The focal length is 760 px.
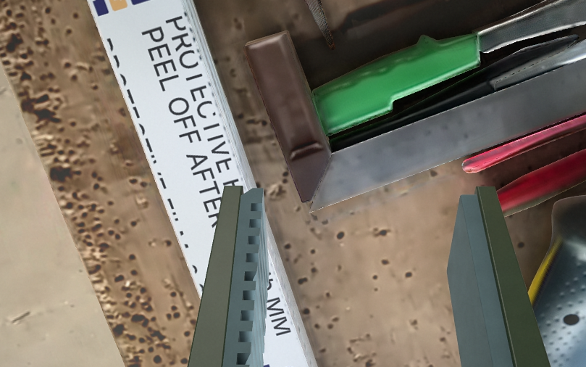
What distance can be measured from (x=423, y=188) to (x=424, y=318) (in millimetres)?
90

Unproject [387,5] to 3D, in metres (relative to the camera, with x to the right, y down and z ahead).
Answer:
(0.056, -0.105, 0.446)

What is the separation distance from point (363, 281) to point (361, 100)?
0.124m

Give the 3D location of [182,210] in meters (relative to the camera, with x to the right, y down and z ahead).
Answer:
(-0.062, 0.015, 0.431)

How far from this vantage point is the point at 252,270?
12.7 centimetres

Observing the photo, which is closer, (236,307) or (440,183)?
(236,307)

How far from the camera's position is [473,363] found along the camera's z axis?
12.8cm

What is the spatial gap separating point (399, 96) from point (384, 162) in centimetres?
4.0

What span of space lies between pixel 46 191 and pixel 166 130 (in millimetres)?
1015

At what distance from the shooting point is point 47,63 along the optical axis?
1.509 ft

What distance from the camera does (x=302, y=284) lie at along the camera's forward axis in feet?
1.625

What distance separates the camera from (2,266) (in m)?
1.405

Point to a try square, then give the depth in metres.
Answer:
(285, 73), 0.430 metres

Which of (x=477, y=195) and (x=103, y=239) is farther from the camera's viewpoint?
(x=103, y=239)

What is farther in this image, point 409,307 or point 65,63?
point 409,307

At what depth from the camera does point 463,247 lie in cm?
13.7

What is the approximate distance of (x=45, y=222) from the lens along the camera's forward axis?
1379mm

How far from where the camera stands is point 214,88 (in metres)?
0.414
